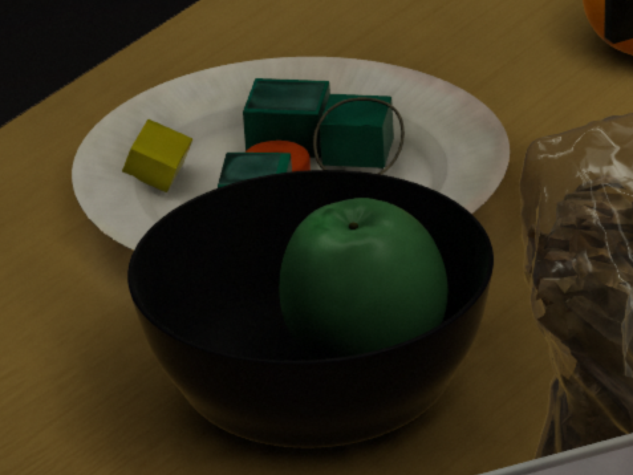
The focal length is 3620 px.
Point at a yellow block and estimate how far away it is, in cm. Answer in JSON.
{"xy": [161, 158], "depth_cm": 186.7}
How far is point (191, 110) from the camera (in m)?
1.928
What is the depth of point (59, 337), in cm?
176.5
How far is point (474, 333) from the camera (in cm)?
166.9
